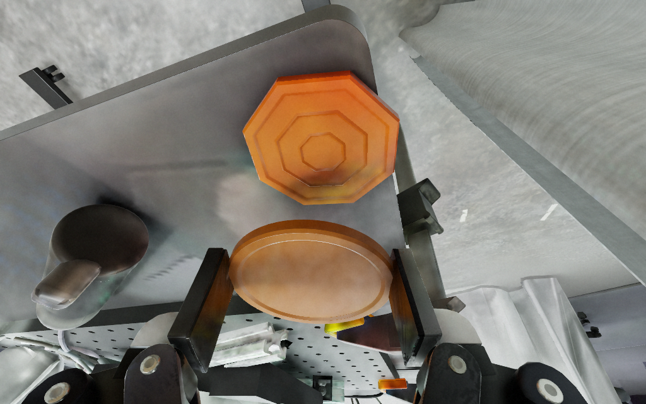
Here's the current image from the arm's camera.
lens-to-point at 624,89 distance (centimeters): 13.3
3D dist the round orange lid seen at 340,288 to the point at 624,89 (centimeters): 16.7
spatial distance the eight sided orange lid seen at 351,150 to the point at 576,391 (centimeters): 9.7
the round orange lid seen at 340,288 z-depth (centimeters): 11.4
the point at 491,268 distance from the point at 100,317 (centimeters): 199.2
